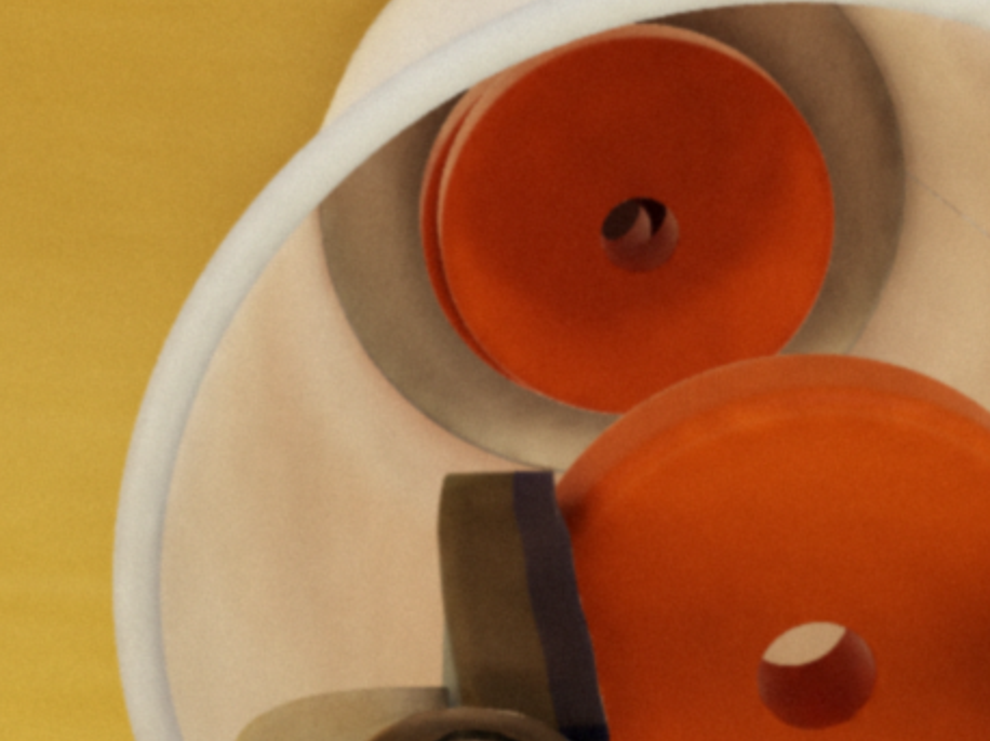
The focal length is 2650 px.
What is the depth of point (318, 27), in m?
0.274
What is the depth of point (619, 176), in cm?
25.2
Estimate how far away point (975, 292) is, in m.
0.253
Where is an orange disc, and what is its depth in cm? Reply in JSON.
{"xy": [649, 78], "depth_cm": 24.9}
